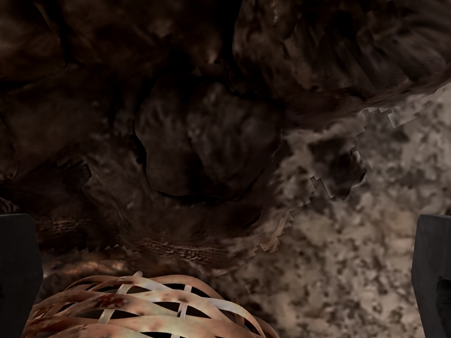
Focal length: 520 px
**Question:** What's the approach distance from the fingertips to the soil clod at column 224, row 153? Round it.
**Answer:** 9 centimeters

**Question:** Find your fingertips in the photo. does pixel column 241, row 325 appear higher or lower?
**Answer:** lower

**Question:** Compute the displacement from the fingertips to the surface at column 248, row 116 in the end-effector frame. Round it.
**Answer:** right by 0 centimeters / up by 1 centimeter / forward by 9 centimeters

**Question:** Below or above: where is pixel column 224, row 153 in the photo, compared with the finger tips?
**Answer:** above

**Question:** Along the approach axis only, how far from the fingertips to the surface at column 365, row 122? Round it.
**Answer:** 13 centimeters

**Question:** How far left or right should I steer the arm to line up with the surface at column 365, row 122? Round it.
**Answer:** right by 5 centimeters

